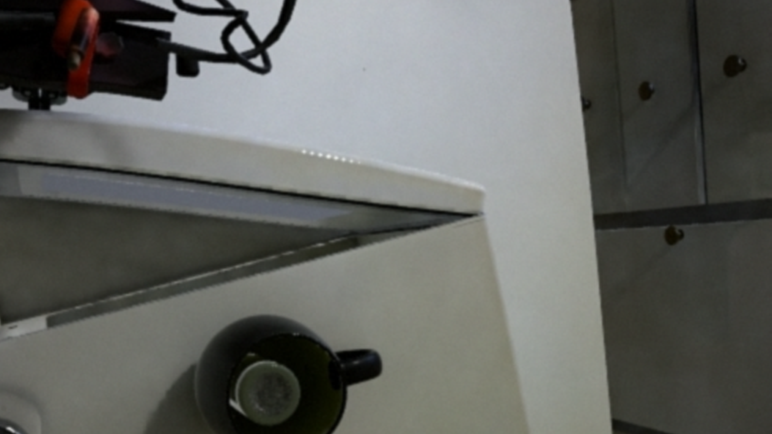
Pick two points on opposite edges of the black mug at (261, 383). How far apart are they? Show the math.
Real span ~ 11.1 cm
Endpoints: (199, 360), (342, 413)
Apparent span = sqrt((342 - 199)**2 + (413 - 360)**2) = 153 px
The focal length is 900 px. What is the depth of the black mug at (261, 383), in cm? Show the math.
Depth = focal length * real span / apparent span = 900 * 11.1 / 153 = 65.3 cm
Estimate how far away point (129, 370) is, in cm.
69.8
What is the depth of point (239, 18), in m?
0.515
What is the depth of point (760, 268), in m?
1.387
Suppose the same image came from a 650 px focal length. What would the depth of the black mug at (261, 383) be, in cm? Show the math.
Depth = focal length * real span / apparent span = 650 * 11.1 / 153 = 47.2 cm
